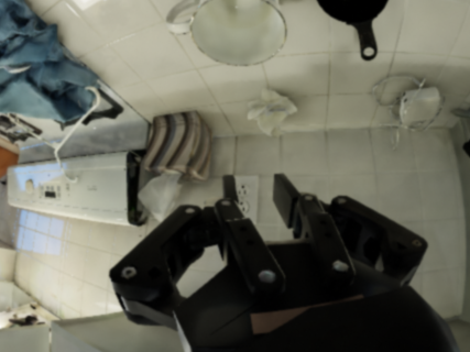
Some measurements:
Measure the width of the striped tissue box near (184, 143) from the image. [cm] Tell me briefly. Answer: Somewhere near 14.7 cm.
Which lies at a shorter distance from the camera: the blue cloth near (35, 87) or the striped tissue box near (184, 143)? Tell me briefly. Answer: Should be the blue cloth.
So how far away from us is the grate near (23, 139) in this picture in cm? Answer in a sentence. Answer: I'd say 74.9 cm.
